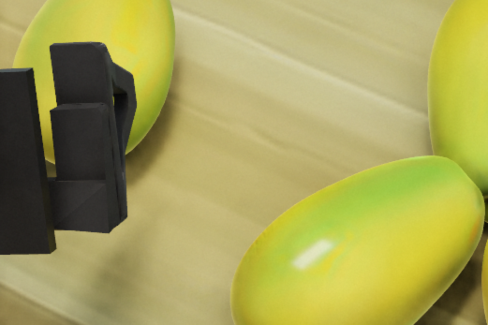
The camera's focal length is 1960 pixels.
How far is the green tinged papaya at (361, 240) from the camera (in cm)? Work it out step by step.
True span ~ 9.2 cm
Edges: (254, 240), (479, 240)
Span in the image = 479 - 254 = 225 px
Distance = focal length * true span / span in the image = 1960 * 9.2 / 225 = 80.1 cm
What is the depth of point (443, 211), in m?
0.768
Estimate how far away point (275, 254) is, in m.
0.745
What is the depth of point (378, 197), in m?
0.761
